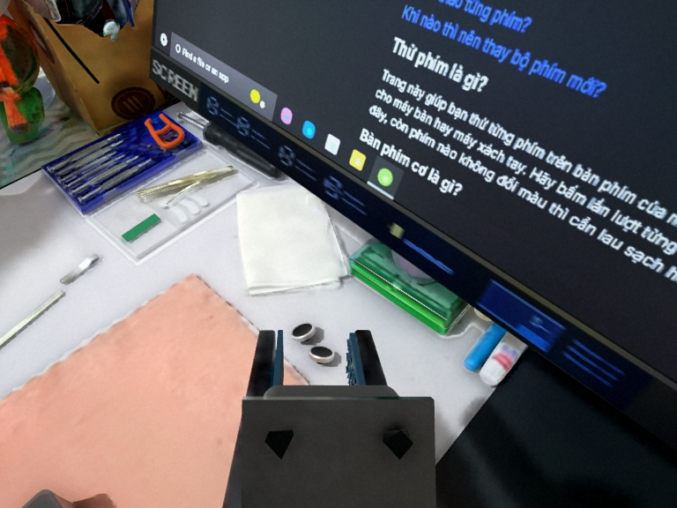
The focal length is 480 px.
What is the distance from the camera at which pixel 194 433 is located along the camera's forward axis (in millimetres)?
267

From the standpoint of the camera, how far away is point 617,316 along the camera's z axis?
0.149 m

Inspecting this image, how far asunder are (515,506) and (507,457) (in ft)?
0.082

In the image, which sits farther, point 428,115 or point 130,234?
point 130,234

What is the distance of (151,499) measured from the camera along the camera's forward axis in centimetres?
24.3

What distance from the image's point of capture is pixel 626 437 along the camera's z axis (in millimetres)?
285

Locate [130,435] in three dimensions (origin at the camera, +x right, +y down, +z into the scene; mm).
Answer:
(-117, 102, 264)

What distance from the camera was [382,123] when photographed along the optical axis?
0.180 meters

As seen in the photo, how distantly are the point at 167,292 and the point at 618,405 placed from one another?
27.0cm

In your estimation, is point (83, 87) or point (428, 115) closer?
point (428, 115)

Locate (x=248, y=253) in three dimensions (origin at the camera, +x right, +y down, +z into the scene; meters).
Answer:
(-0.069, 0.000, 0.361)

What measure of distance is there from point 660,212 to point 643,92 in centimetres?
3.2

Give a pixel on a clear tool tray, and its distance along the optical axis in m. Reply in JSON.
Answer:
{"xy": [133, 224], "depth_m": 0.376}

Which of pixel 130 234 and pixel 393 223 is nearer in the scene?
pixel 393 223

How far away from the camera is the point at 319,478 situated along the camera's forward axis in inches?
2.64

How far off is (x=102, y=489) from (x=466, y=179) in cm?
23.6

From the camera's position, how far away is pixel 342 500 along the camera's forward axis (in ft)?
0.221

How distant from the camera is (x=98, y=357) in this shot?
294mm

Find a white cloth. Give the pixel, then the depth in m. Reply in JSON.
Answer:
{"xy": [271, 222], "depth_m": 0.383}
